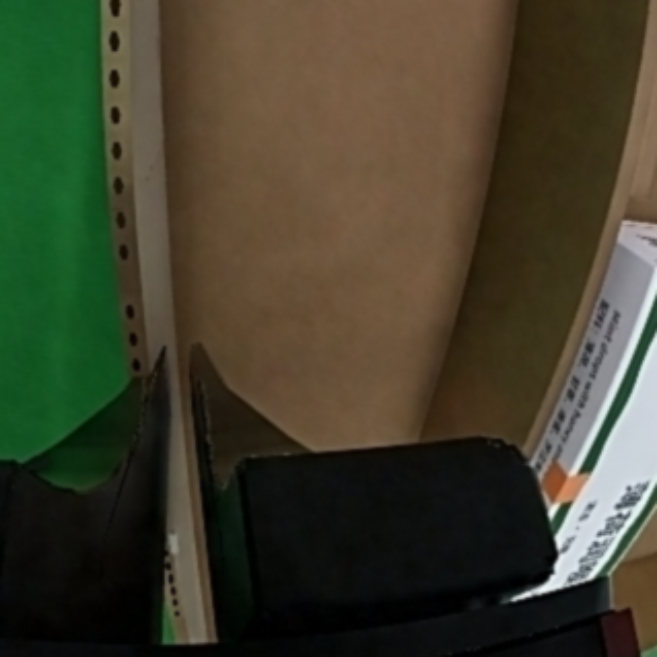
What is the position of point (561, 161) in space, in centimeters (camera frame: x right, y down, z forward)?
(6.2, -4.2, 13.9)

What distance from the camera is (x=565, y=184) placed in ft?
0.453

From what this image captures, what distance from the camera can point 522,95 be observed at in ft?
0.499

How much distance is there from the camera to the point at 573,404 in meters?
0.150

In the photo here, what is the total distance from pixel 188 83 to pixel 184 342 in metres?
0.081

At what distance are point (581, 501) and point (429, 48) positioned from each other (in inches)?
5.45

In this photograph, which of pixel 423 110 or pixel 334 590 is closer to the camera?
pixel 334 590

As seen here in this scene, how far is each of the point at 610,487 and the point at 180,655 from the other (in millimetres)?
167

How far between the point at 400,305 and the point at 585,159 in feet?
0.268

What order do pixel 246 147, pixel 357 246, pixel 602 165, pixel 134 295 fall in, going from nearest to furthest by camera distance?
pixel 134 295
pixel 602 165
pixel 246 147
pixel 357 246

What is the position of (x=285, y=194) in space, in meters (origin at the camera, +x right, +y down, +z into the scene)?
(-0.012, -0.038, 0.163)

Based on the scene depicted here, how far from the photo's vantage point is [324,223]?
0.171 m

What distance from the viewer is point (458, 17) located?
0.148m

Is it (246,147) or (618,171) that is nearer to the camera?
(618,171)

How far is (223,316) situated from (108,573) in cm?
12.5

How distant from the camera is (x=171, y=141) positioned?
0.147m

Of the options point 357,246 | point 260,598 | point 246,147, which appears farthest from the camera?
point 357,246

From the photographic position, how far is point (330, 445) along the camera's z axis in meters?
0.218

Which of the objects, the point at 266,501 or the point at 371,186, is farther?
the point at 371,186

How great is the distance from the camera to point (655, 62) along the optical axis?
10.7cm

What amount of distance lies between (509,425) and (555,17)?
113 mm

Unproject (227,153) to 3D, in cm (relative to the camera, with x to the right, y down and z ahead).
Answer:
(-2.7, -4.8, 15.3)

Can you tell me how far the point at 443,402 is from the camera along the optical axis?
205 mm
